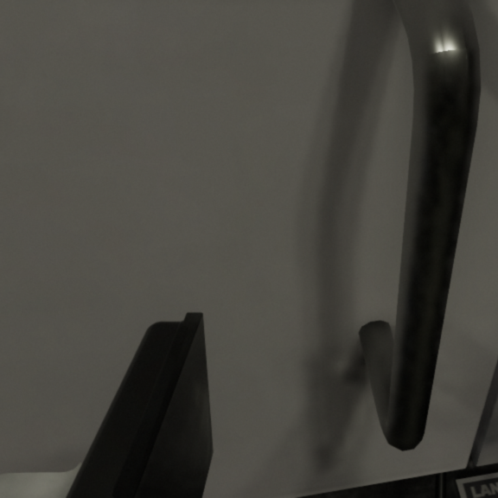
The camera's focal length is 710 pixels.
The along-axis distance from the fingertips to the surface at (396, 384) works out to 26 mm.
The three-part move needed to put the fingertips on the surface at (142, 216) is 39 mm to the left, 10 mm up and 40 mm forward.
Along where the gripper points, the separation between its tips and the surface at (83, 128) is 29 mm.
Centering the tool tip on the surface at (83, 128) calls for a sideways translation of 44 mm to the left.
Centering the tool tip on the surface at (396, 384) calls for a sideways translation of 8 mm to the right.
